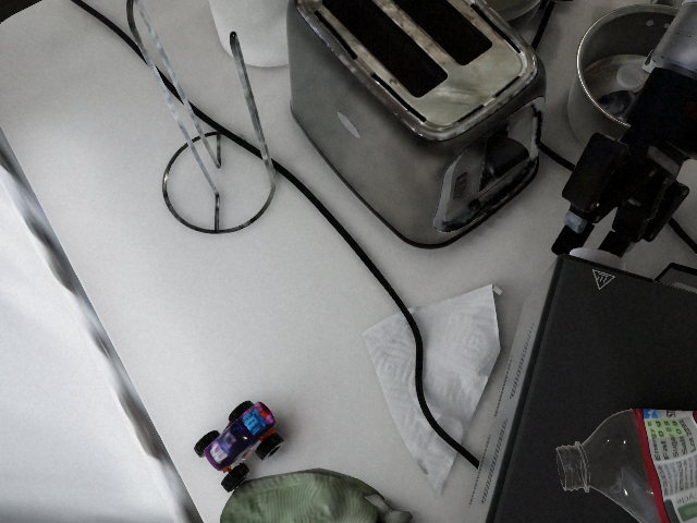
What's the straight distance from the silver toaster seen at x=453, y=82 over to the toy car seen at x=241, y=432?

The distance is about 350 millimeters.

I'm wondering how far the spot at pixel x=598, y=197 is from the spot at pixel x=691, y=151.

About 82 millimeters, straight-line.

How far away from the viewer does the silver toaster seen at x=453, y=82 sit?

I'd say 586 millimeters.

